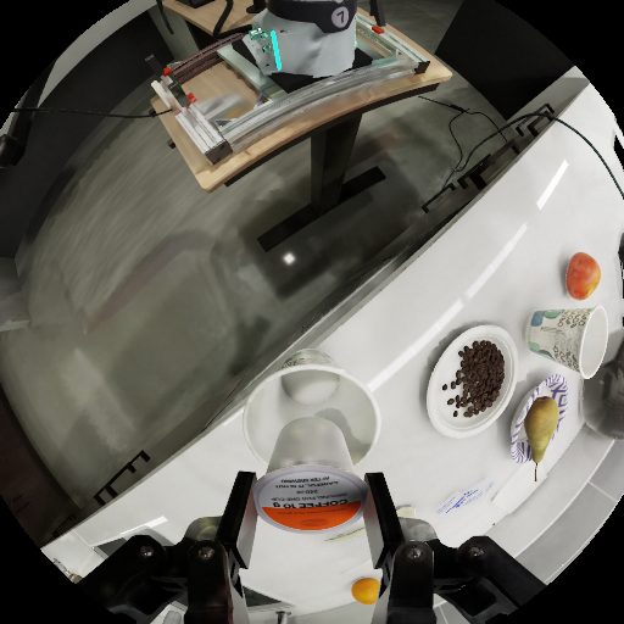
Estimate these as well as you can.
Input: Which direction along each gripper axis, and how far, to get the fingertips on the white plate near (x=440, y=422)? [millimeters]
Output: The hand-frame displacement from the fingertips to the white plate near (x=440, y=422) is 154 millimeters right, 77 millimeters down and 152 millimeters forward.
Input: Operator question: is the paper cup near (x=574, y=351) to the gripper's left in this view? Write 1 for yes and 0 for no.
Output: 0
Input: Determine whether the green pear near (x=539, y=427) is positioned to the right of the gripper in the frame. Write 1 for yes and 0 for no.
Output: 1
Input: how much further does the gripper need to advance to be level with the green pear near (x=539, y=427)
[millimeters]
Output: Roughly 115 millimeters.
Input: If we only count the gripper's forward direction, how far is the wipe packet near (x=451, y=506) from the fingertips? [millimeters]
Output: 151 millimeters.
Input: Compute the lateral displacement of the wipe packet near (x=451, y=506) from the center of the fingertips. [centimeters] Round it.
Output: Roughly 23 centimeters right for the wipe packet near (x=451, y=506).
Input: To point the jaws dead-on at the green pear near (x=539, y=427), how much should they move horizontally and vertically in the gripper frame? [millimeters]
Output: The alignment correction needed for the green pear near (x=539, y=427) in the gripper's own frame is 319 millimeters right and 102 millimeters down.
